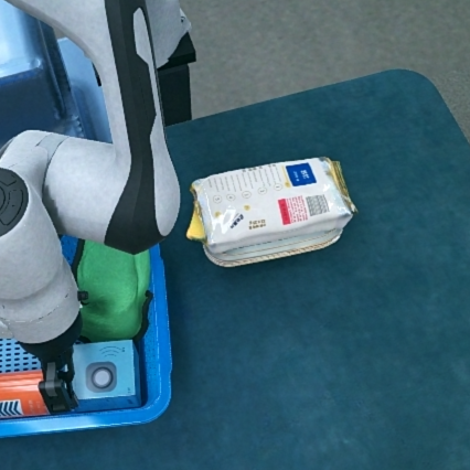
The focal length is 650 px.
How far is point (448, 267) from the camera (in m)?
0.908
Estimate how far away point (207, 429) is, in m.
0.836
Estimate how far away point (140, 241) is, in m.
0.590
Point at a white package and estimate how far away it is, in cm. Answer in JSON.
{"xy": [309, 204], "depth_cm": 83.0}
